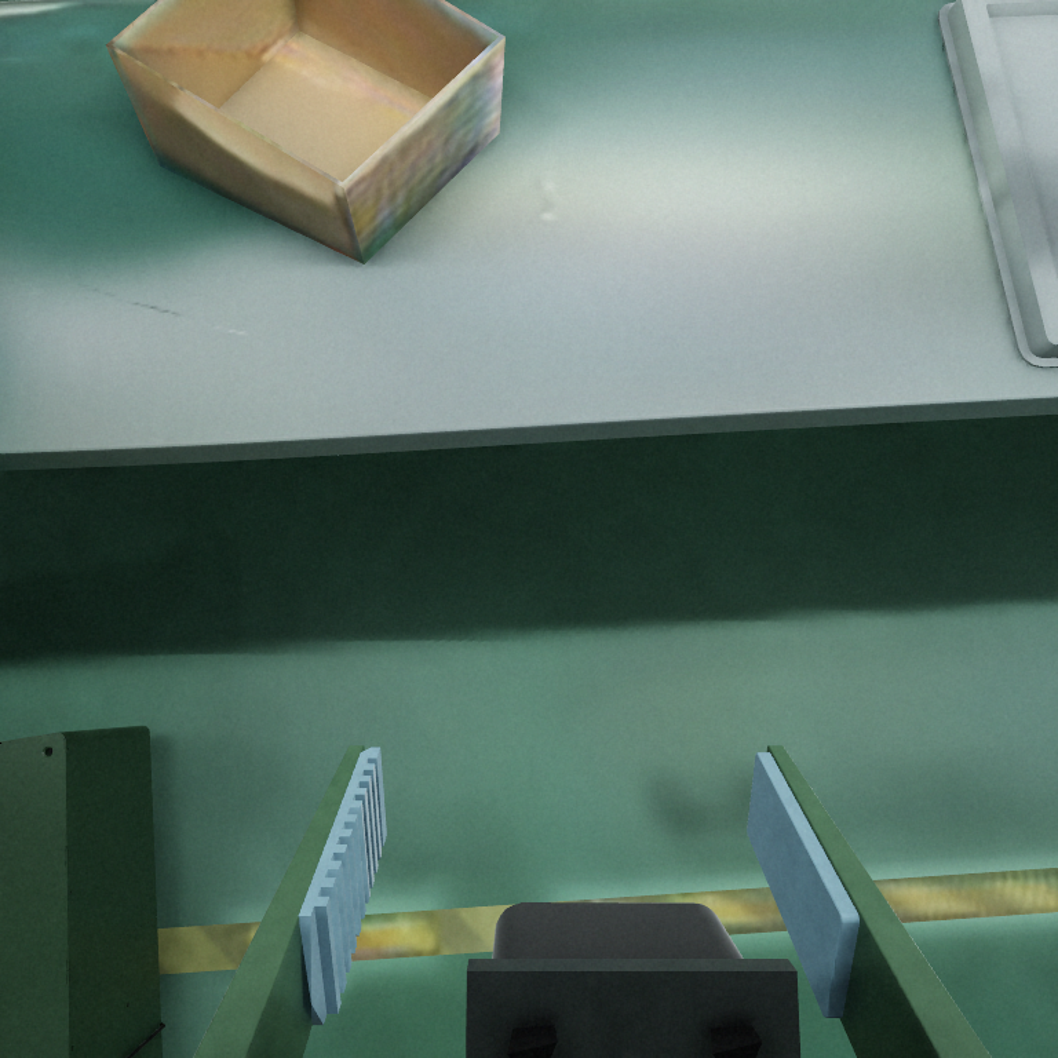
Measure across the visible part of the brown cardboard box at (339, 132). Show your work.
Actual size ≈ 25.5 cm
Opposite edges: (144, 132), (500, 132)
Size in pixels = 500 − 144 = 356 px
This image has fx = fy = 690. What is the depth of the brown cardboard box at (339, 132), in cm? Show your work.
Distance = focal length × actual size / size in pixels = 690 × 25.5 / 356 = 49.4 cm
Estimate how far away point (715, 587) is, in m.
1.117
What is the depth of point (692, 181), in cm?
52.2
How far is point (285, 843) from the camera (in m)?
1.025
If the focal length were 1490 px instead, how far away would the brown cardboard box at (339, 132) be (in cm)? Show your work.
Distance = focal length × actual size / size in pixels = 1490 × 25.5 / 356 = 106.7 cm
